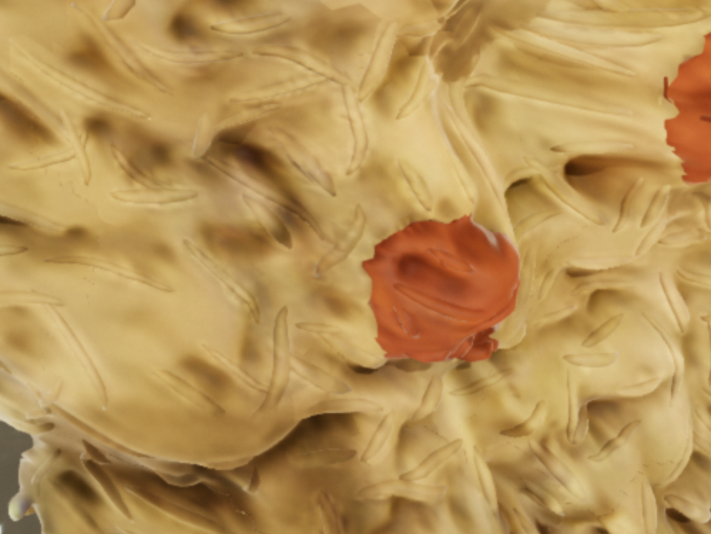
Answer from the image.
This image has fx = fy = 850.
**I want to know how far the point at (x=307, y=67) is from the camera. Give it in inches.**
about 3.7 in

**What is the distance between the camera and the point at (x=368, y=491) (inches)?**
about 4.2 in

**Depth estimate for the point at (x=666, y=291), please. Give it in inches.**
about 4.5 in

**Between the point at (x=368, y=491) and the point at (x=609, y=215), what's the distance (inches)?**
about 1.8 in

